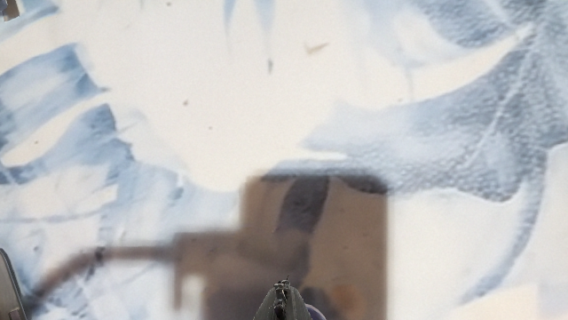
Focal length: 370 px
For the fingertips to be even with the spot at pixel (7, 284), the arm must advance 18 millimeters.
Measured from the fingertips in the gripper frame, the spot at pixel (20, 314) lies 85 millimeters to the left, 21 millimeters down and 14 millimeters forward.
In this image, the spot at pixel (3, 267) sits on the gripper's left.
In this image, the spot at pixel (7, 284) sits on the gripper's left.
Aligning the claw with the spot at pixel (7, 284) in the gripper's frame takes 90 millimeters to the left and 12 millimeters down.
